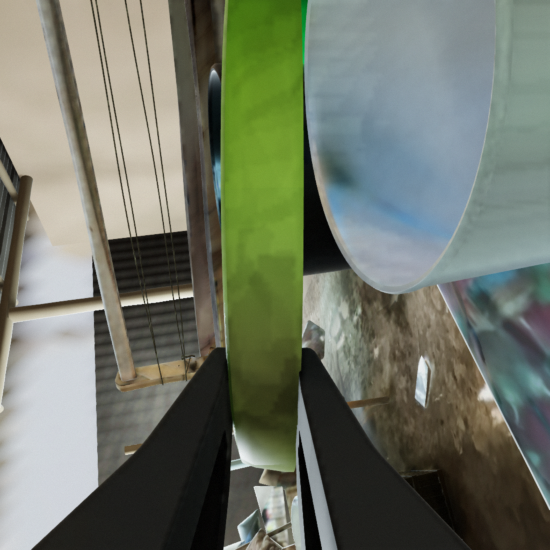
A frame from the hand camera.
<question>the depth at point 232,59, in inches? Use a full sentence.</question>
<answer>From where the picture was taken, point 232,59 is about 3.1in away.</answer>
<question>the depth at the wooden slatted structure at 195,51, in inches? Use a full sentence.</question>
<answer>From where the picture was taken, the wooden slatted structure at 195,51 is about 19.3in away.</answer>
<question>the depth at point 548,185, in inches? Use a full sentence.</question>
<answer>From where the picture was taken, point 548,185 is about 4.5in away.</answer>
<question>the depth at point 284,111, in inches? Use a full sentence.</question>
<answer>From where the picture was taken, point 284,111 is about 2.9in away.</answer>
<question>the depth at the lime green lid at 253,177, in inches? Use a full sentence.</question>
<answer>From where the picture was taken, the lime green lid at 253,177 is about 2.9in away.</answer>
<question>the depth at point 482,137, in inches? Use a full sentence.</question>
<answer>From where the picture was taken, point 482,137 is about 9.3in away.</answer>
